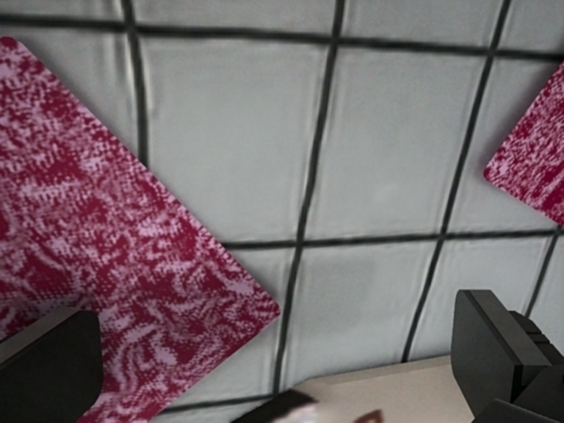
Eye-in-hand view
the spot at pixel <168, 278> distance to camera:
143 mm
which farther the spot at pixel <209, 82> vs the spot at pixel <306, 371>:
the spot at pixel <306, 371>
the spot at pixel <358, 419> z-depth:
182 mm
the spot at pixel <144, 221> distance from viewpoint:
134 mm
